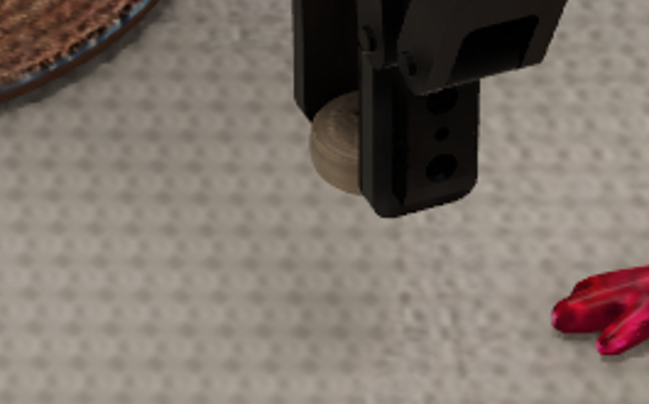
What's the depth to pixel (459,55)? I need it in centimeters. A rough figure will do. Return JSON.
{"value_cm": 87}

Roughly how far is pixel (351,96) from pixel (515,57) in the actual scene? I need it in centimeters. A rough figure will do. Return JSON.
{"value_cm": 7}

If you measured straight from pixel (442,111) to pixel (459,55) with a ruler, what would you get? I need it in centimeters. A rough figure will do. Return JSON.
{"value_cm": 3}

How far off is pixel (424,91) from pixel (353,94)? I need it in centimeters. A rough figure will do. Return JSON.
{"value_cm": 7}

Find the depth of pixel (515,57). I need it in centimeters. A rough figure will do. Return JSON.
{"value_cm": 87}

